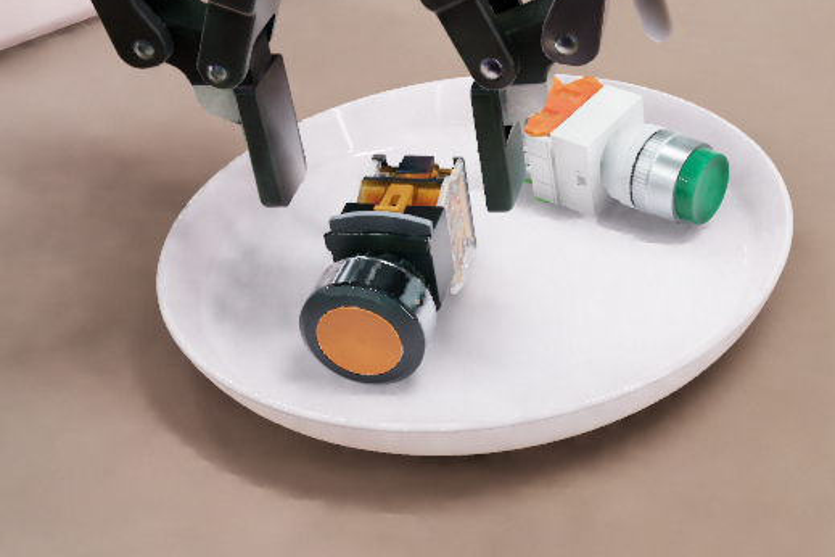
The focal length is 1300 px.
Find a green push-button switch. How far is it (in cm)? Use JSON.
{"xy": [583, 163], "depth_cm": 40.4}
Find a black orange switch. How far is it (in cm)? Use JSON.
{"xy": [388, 251], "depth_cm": 35.8}
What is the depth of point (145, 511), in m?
0.33
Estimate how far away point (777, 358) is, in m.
0.36
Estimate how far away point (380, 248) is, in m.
0.35
